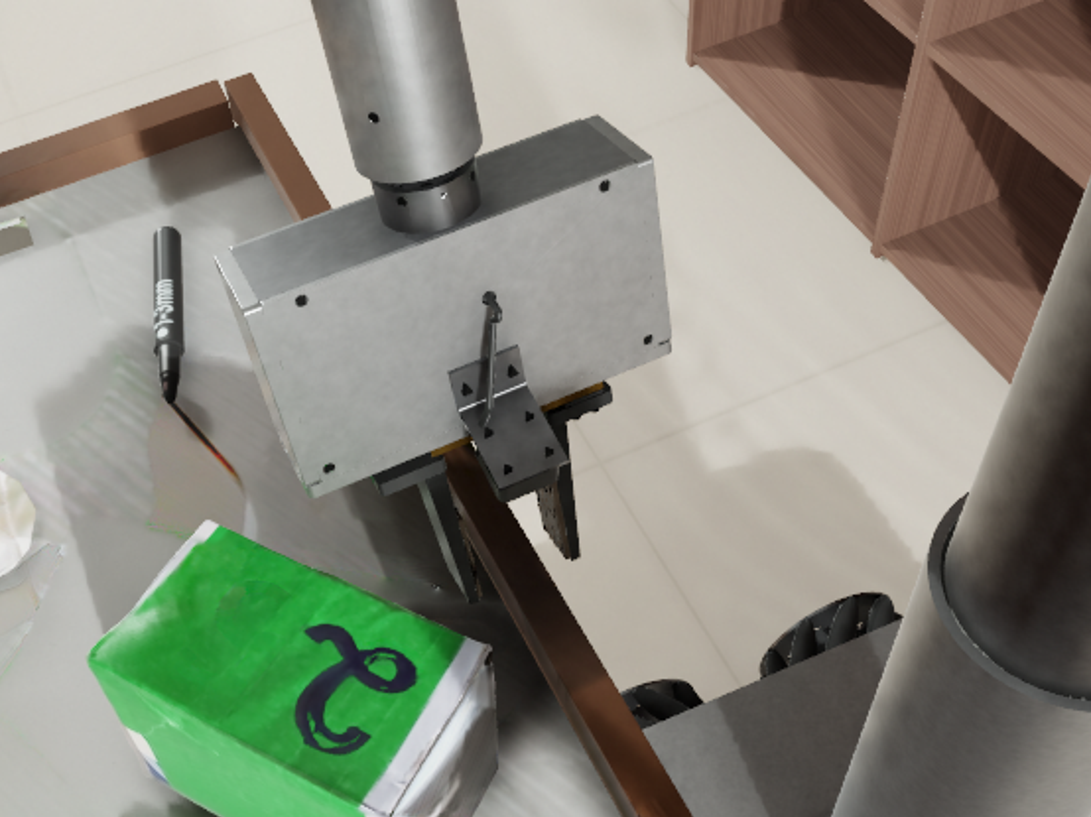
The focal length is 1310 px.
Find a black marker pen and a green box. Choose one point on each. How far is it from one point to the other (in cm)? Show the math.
Black marker pen: at (168, 365), depth ≈ 67.1 cm
Green box: at (207, 690), depth ≈ 46.5 cm
Difference across the image ≈ 14.6 cm
Depth difference = 67.1 - 46.5 = 20.6 cm
Distance = √(difference across the image² + depth difference²) = √(14.6² + 20.6²) = 25.2 cm
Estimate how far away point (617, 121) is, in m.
2.276
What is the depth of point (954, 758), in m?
0.789
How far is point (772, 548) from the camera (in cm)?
174.8
